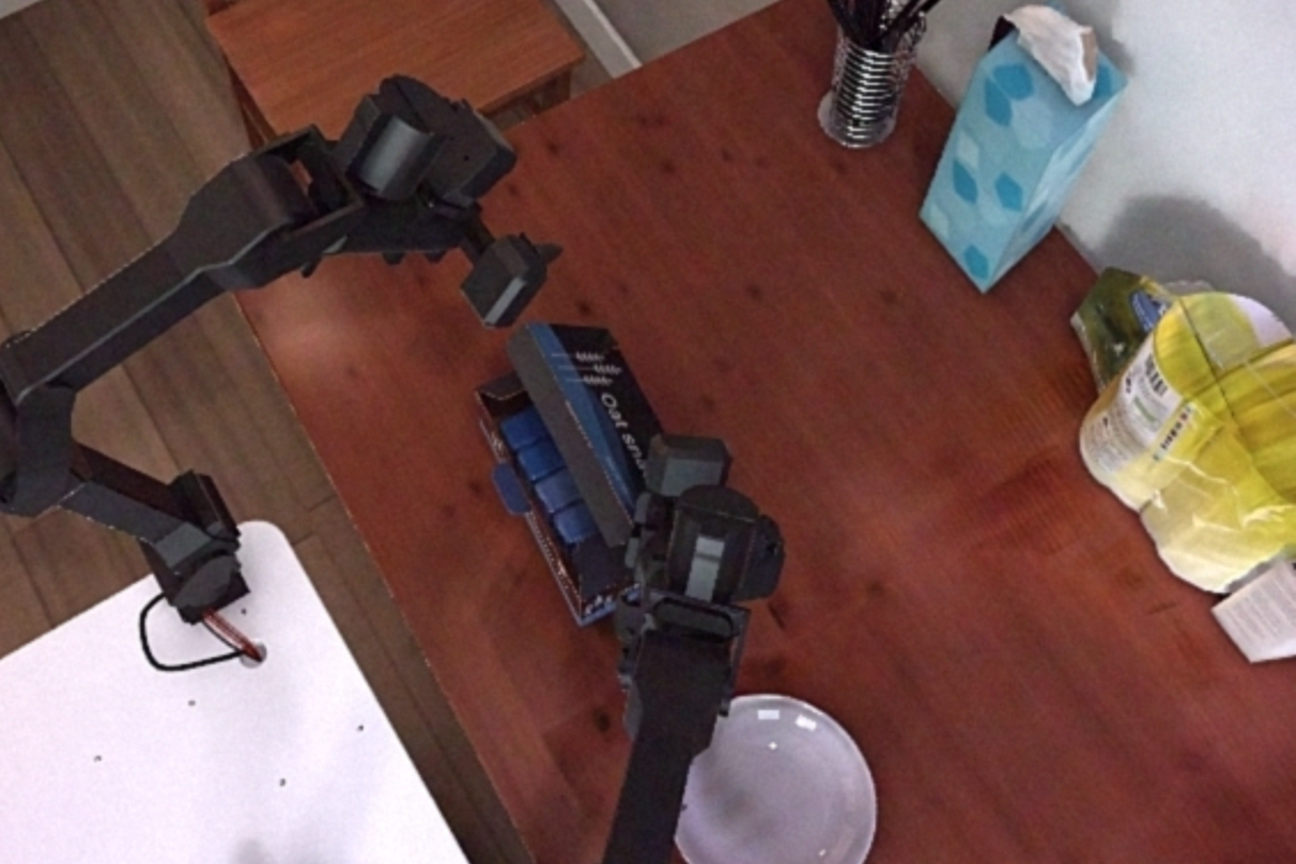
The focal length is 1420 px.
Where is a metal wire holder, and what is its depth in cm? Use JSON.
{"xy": [832, 127], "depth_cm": 156.3}
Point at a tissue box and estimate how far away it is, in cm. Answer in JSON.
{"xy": [986, 228], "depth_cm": 140.2}
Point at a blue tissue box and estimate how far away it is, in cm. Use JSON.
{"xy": [1053, 129], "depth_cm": 125.2}
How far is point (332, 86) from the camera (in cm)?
198.5
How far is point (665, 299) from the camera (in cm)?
147.2
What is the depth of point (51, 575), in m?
2.121
